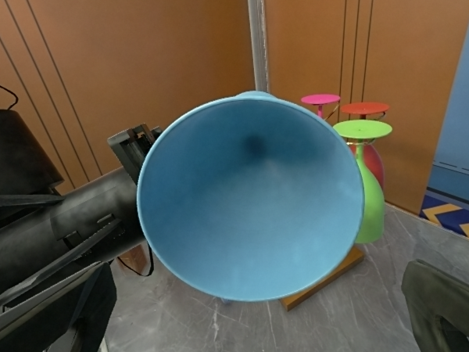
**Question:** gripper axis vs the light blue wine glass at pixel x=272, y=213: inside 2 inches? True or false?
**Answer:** true

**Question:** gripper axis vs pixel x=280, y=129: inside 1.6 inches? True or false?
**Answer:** true

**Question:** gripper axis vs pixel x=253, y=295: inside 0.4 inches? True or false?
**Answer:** false

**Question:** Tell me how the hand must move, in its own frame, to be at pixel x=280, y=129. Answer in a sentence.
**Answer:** The gripper should go 0.6 inches right, 0.8 inches up and 4.0 inches forward.

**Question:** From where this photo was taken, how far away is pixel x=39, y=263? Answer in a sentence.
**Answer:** Relative to the camera, pixel x=39, y=263 sits at a depth of 6.1 inches.

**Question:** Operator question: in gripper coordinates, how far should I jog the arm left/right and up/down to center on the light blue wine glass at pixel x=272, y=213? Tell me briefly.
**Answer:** Move 0.4 inches right and 1.0 inches down.

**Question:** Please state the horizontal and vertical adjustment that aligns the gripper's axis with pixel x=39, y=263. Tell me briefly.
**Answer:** You'd move 5.4 inches left and 2.1 inches down.

